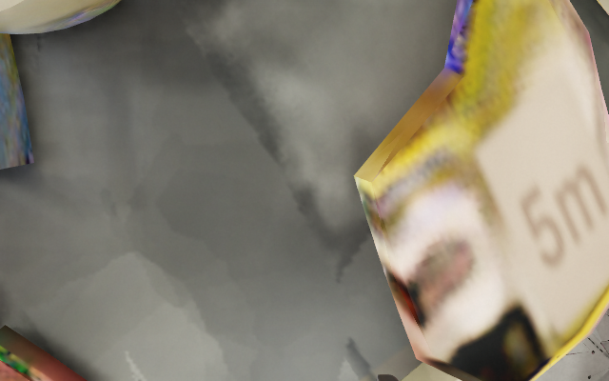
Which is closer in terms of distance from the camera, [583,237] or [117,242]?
[583,237]

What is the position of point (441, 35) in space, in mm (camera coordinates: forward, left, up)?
(161, -35, 40)

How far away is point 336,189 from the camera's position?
0.167 metres

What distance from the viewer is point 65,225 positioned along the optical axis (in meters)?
0.169

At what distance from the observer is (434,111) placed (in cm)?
12.6

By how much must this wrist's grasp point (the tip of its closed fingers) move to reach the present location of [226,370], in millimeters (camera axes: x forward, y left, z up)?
(63, 17, -12)

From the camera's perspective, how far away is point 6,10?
0.114 meters

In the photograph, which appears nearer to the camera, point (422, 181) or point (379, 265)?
point (422, 181)

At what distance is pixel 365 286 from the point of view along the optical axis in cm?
17.1

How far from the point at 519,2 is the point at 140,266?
0.377 ft

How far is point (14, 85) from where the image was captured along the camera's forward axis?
160 millimetres

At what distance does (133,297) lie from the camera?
0.565 feet

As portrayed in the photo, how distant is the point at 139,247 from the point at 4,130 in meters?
0.045

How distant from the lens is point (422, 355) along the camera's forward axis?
0.451ft

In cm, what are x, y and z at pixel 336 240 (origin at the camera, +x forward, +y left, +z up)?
(16.9, -0.9, -1.4)

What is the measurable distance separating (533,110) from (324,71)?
57 millimetres

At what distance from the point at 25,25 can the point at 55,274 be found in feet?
0.226

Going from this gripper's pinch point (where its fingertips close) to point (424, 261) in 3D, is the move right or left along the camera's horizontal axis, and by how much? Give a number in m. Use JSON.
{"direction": "right", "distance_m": 0.030}

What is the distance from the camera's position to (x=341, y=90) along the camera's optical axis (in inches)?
6.42

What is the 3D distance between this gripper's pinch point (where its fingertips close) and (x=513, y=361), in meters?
0.054

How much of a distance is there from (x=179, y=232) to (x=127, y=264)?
0.055 feet

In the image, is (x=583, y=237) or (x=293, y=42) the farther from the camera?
(x=293, y=42)

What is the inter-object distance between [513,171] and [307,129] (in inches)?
2.25

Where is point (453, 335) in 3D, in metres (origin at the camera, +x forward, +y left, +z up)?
(0.133, -0.032, -0.031)
